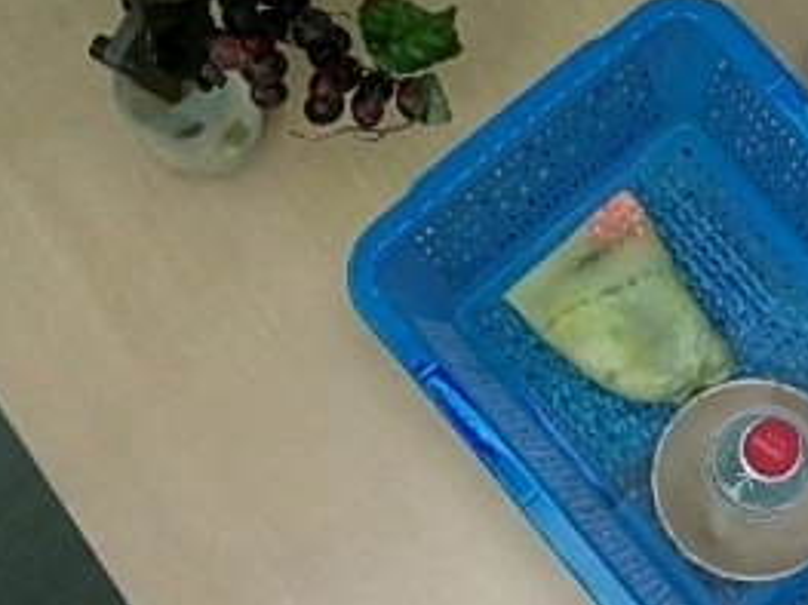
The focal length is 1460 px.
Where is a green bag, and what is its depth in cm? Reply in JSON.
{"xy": [658, 342], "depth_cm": 88.9}
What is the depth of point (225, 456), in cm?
91.0
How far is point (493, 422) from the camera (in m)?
0.801
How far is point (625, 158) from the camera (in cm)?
92.0
